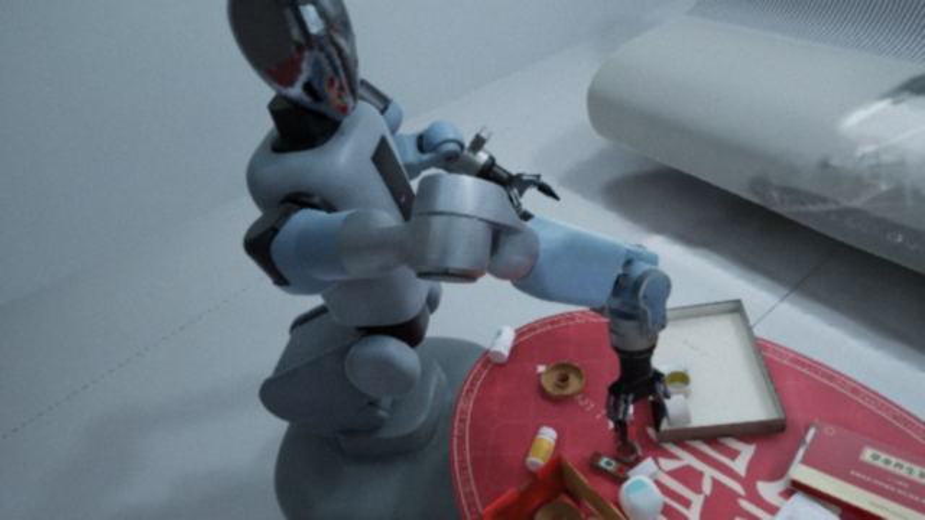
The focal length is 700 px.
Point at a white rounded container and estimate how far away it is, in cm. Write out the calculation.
Position in the image: (638, 496)
Endpoints: (618, 497), (661, 497)
Apparent size = 661 − 618 = 43 px
Actual size ≈ 6.5 cm
Distance from the camera = focal length × actual size ÷ apparent size = 700 × 6.5 ÷ 43 = 105.8 cm
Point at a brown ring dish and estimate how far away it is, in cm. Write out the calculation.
Position in the image: (548, 387)
Endpoints: (542, 385), (583, 375)
Apparent size = √((583 − 542)² + (385 − 375)²) = 42 px
Actual size ≈ 8.3 cm
Distance from the camera = focal length × actual size ÷ apparent size = 700 × 8.3 ÷ 42 = 138.3 cm
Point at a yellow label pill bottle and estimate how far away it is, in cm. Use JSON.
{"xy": [542, 438], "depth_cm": 122.1}
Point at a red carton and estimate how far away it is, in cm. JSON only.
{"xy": [544, 488], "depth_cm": 114.0}
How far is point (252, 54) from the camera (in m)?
0.999
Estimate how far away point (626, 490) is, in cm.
109.3
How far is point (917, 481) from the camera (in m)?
1.026
